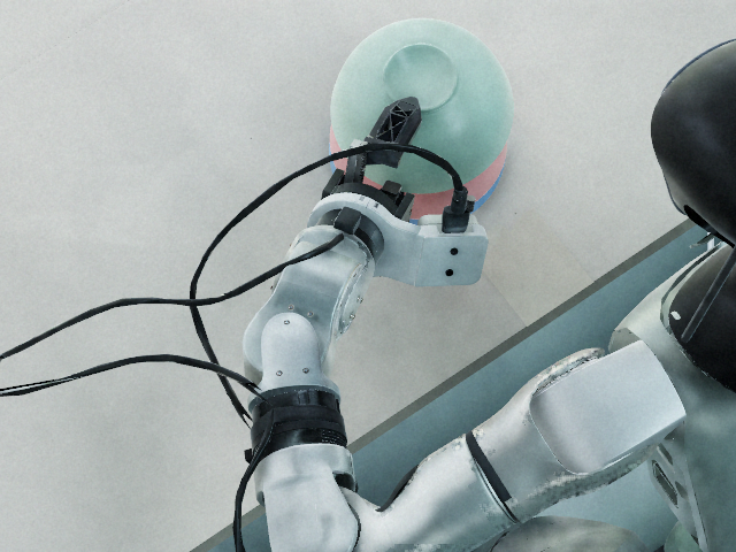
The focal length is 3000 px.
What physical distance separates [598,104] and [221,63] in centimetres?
29.0

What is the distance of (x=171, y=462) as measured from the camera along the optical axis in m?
2.168

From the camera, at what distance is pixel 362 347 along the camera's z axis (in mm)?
2201

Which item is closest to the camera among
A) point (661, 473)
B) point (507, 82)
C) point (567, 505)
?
point (661, 473)

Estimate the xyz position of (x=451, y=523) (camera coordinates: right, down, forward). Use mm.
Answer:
(52, 155, 1873)

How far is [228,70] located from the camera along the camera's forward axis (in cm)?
229.3

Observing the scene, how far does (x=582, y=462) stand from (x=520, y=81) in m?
0.498

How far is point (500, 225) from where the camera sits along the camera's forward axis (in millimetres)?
2237

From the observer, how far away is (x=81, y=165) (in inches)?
89.12

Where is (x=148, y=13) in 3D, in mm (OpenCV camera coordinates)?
(-169, -203, 2314)

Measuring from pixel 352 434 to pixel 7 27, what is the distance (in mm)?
429

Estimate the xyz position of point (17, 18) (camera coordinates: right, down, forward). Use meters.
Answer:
(-0.270, -0.198, 2.314)

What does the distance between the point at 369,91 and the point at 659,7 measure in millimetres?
294

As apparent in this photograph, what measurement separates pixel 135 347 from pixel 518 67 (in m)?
0.366

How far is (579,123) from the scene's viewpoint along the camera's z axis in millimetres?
2269

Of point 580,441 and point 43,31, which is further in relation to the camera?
point 43,31

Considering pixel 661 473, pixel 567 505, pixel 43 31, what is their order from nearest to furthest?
pixel 661 473
pixel 43 31
pixel 567 505

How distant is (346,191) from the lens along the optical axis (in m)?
2.052

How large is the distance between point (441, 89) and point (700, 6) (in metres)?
0.285

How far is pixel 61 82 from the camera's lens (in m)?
2.292

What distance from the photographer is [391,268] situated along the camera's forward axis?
2061 millimetres

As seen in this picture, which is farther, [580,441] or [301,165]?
[301,165]

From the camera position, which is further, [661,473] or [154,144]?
[154,144]
